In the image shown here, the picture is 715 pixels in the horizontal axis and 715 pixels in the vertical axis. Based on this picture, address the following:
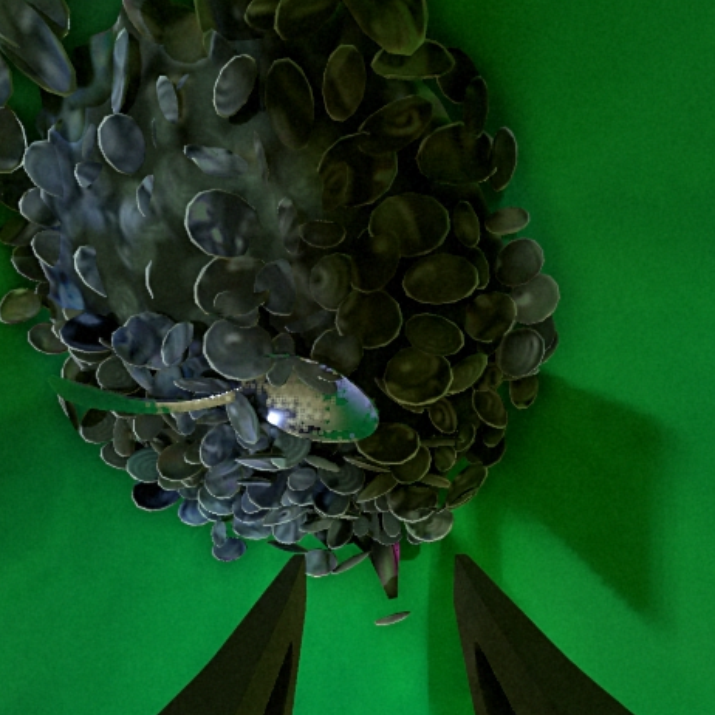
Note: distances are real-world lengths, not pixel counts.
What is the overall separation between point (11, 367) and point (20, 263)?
0.059m

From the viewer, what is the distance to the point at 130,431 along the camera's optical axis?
0.593ft

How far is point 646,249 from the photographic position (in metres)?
0.080

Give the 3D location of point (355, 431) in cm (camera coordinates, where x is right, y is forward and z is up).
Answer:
(0.0, 11.8, -2.2)

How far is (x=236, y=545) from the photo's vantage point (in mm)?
217

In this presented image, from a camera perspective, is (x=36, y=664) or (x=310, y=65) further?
(x=36, y=664)

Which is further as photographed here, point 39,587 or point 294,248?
point 39,587

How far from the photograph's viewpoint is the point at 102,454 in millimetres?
196

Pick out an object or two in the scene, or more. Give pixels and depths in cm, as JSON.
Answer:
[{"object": "metal spoon", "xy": [305, 407], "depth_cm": 13.1}, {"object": "dark olive disc", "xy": [398, 440], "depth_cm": 14.0}]

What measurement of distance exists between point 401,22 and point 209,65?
63 millimetres

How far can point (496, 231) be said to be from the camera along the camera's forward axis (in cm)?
10.3

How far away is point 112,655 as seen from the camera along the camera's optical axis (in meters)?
0.187

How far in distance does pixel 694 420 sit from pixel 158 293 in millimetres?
182

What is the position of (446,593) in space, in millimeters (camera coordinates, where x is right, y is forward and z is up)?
(49, 192, -121)

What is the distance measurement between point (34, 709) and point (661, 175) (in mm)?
300

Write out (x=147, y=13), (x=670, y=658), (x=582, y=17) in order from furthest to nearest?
(x=670, y=658) → (x=147, y=13) → (x=582, y=17)

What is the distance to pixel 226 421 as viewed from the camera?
0.154 meters

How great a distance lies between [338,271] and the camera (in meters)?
0.101
